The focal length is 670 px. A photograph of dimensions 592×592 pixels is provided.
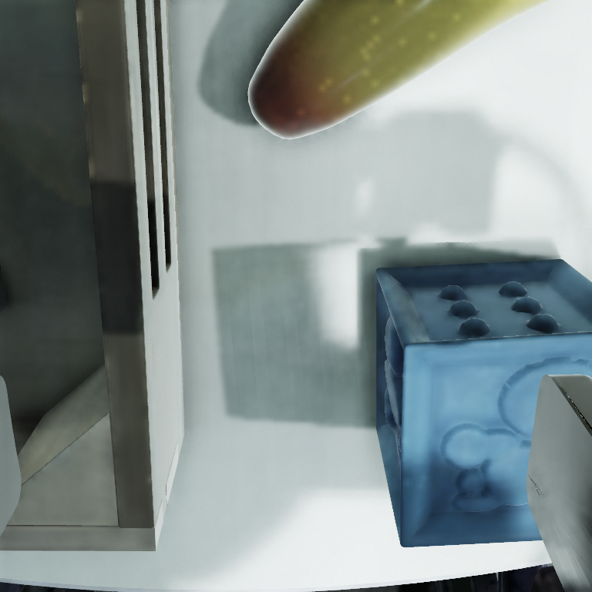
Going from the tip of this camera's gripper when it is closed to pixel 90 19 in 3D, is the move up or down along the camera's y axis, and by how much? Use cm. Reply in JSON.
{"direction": "up", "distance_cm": 6.6}

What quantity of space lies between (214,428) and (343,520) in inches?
2.14

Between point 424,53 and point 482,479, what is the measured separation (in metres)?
0.10

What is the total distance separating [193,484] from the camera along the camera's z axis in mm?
218

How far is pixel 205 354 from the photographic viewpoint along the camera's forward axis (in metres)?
0.20

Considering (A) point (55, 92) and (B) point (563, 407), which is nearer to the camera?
(B) point (563, 407)

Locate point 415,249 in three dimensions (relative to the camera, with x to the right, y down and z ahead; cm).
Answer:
(3.4, -1.3, 19.1)

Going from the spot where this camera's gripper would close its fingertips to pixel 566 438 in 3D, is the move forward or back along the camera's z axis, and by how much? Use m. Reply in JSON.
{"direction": "back", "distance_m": 0.023}

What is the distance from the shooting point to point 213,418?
0.687 feet

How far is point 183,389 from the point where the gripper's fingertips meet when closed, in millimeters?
102

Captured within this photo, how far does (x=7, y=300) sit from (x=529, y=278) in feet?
0.48

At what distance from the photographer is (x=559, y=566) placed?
0.09 meters

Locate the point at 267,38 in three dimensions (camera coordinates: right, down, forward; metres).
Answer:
(-0.007, -0.065, 0.171)

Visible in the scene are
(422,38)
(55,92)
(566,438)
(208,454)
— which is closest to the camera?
(566,438)

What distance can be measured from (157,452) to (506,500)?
83 mm

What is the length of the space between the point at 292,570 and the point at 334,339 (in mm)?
87

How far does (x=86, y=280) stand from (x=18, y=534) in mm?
68

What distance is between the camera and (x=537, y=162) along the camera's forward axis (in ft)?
0.60

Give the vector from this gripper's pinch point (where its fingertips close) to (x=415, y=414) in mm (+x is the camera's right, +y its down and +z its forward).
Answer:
(30, 9, 40)

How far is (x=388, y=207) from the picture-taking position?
0.613ft

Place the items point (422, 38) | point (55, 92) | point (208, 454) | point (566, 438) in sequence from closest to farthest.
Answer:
point (566, 438) < point (422, 38) < point (55, 92) < point (208, 454)

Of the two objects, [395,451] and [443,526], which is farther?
[395,451]

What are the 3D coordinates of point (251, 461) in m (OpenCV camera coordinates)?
(-0.014, 0.053, 0.215)

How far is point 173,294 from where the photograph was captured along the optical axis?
180mm

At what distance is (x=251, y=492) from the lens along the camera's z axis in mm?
219

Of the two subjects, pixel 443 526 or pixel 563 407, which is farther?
pixel 443 526

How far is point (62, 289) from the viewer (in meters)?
0.19
